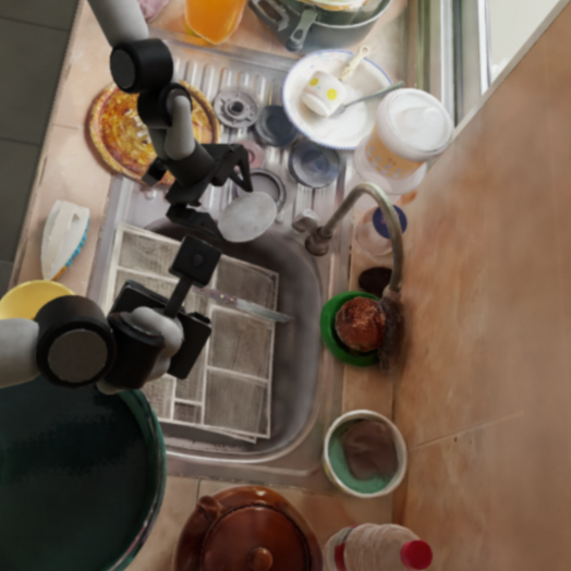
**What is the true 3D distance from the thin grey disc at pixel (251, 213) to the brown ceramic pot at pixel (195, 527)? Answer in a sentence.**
The distance of the thin grey disc at pixel (251, 213) from the brown ceramic pot at pixel (195, 527) is about 445 mm.

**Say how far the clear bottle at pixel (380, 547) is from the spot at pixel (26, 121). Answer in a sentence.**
The distance of the clear bottle at pixel (380, 547) from the spot at pixel (26, 121) is about 1820 mm.

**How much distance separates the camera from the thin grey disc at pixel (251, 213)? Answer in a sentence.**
The camera's distance to the thin grey disc at pixel (251, 213) comes out to 1041 mm.

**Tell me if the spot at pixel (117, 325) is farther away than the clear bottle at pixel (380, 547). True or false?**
False.

